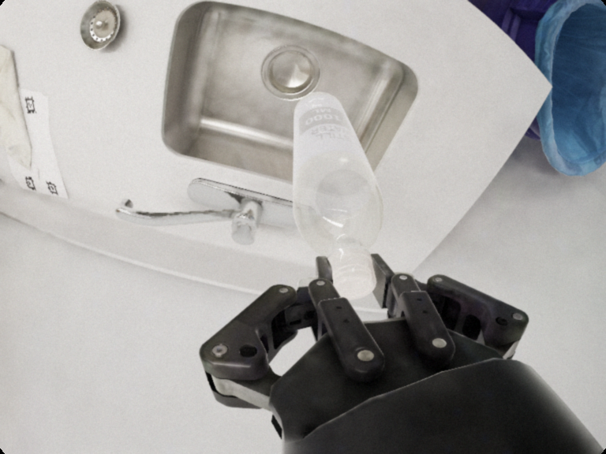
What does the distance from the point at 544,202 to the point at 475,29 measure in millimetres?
668

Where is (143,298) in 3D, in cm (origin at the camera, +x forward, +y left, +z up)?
(42.2, 31.0, -13.8)

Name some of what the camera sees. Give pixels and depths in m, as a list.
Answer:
- faucet spout (162,220): 0.343 m
- water bottle (343,180): 0.172 m
- white paper sheet (42,167): 0.383 m
- faucet lever handle (242,224): 0.388 m
- sink drain strainer (100,26): 0.214 m
- faucet base plate (198,191): 0.446 m

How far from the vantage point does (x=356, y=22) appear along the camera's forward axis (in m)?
0.267

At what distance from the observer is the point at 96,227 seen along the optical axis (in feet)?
1.519

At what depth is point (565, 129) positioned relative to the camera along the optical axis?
0.493m

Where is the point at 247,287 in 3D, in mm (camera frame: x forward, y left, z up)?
(514, 115, -124)

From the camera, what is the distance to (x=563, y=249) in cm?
46.9

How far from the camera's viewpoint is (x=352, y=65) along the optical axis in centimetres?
43.5

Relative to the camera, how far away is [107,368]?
0.304m

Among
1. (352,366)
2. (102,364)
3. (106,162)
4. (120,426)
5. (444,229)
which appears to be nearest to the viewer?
(352,366)

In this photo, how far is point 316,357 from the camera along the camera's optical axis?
0.256 feet

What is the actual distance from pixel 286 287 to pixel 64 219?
647 mm

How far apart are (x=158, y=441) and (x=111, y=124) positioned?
0.540 m

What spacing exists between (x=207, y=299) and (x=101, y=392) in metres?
0.281

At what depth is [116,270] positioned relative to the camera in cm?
43.4

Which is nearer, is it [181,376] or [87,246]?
[181,376]

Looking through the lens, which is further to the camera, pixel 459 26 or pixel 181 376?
pixel 181 376
